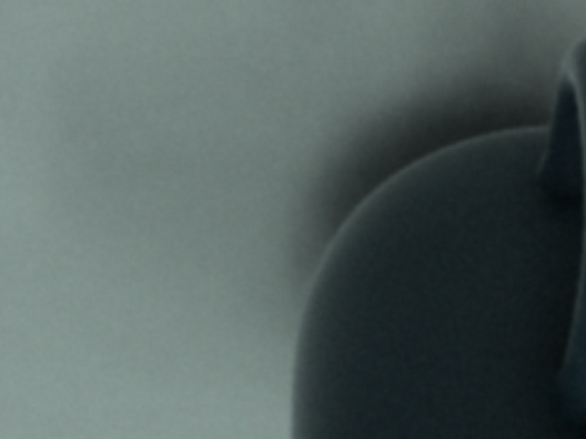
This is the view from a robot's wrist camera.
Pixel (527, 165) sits 18.6 cm from the camera.
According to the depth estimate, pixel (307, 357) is 19.5 cm from the camera.
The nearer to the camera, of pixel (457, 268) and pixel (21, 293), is pixel (457, 268).
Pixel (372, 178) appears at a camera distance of 22.0 cm.
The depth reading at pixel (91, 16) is 20.1 cm.
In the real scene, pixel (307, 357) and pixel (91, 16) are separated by 6.9 cm, point to point.
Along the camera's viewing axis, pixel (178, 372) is 26.8 cm out.
